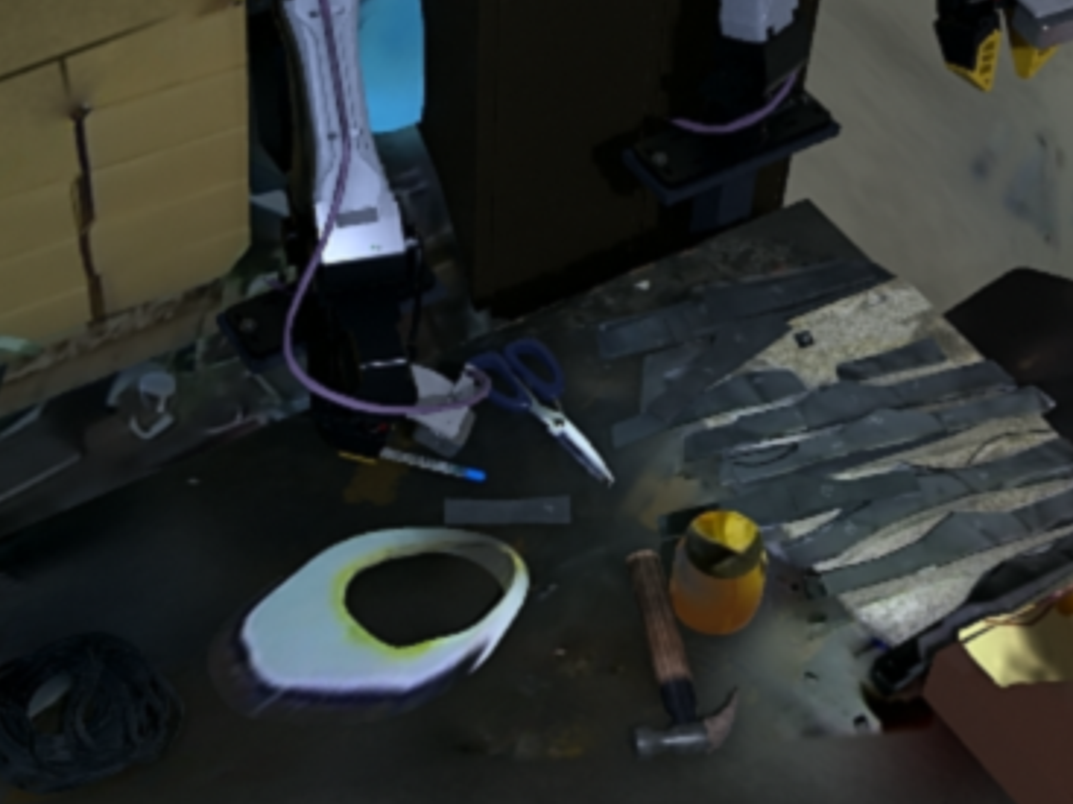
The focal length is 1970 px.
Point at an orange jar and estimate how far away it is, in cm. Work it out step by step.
Location: (720, 609)
Edges: (669, 581), (759, 597)
Size in the image = √((759 - 669)² + (597 - 581)²) = 91 px
Physical size ≈ 7.4 cm
Depth = focal length × physical size / size in the image = 1970 × 7.4 / 91 = 160.2 cm
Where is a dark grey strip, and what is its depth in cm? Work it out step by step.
Location: (536, 507)
Edges: (445, 508), (569, 508)
Size in the image = 569 - 445 = 124 px
Physical size ≈ 11.0 cm
Depth = focal length × physical size / size in the image = 1970 × 11.0 / 124 = 174.8 cm
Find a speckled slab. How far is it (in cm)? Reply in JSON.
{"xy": [881, 325], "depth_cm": 184.5}
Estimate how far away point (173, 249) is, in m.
2.246
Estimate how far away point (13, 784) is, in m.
1.606
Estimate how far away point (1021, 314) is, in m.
2.149
